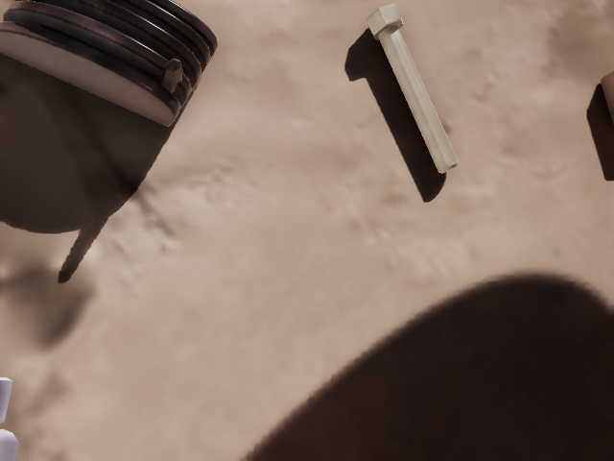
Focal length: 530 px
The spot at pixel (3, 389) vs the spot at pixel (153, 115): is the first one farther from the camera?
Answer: No
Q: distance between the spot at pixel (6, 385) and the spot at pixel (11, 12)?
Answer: 129 millimetres
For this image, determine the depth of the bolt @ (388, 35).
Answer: 242 millimetres
